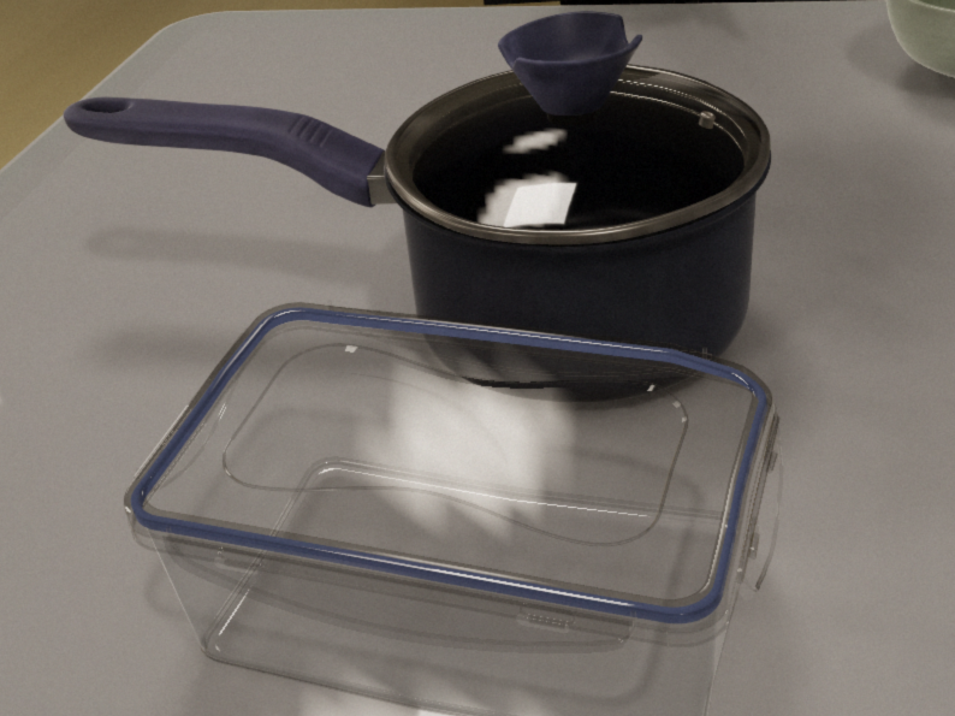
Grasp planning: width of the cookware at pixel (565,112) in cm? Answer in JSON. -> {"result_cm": 16.3}
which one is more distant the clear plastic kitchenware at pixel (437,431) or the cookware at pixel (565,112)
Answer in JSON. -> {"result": "cookware"}
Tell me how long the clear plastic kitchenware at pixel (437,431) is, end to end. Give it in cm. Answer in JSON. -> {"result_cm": 20.6}
